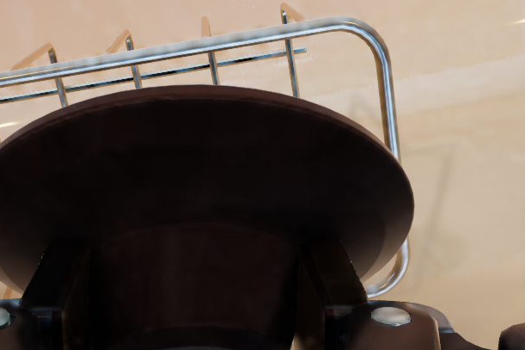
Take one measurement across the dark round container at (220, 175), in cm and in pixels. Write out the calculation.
Real size: about 5.0 cm
Edge pixels: (88, 308), (298, 98)
Size in the image = sqrt((298 - 88)^2 + (308 - 98)^2) = 297 px
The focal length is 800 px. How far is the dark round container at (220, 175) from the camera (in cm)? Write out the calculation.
Depth = focal length * real size / size in the image = 800 * 5.0 / 297 = 13.5 cm
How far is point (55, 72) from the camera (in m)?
0.175
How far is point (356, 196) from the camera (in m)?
0.135
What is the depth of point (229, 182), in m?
0.127
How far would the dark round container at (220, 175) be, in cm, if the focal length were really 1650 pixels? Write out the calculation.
Depth = focal length * real size / size in the image = 1650 * 5.0 / 297 = 27.8 cm
